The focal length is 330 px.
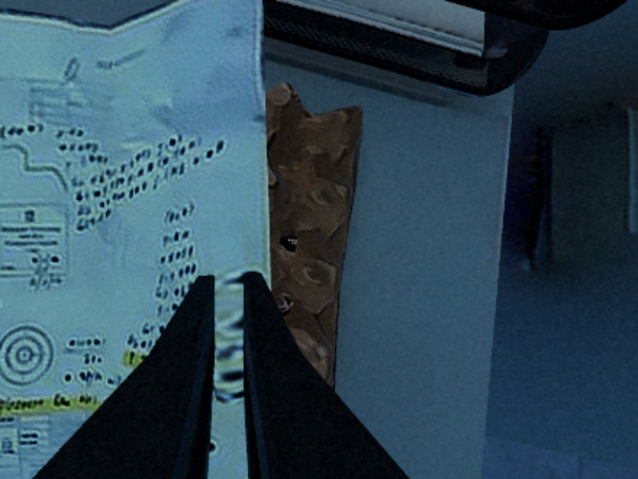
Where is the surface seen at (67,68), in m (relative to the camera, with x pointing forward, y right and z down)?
(0.109, -0.104, -0.071)

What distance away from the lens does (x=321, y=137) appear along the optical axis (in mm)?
240

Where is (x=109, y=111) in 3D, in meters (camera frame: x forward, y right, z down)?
(0.116, -0.088, -0.054)

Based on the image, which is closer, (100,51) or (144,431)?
(144,431)

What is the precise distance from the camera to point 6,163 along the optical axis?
99 mm

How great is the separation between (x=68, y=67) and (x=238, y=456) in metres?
0.154

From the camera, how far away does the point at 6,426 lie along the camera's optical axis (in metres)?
0.103

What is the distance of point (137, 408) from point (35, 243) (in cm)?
11.2

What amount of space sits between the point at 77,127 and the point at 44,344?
88mm

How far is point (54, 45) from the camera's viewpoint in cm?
10.7

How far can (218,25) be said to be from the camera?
0.107 metres

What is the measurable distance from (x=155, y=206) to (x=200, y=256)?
0.030 metres

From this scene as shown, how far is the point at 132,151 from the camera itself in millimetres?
113

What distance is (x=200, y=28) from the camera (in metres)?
0.108

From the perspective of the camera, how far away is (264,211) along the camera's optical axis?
9.8 centimetres

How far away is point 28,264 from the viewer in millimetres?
107

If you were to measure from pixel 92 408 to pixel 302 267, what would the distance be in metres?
0.139

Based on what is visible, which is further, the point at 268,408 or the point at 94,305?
the point at 94,305

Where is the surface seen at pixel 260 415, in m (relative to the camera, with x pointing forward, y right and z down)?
(0.045, -0.009, 0.023)

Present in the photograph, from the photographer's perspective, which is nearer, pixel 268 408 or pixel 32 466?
pixel 268 408

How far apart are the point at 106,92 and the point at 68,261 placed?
73 millimetres
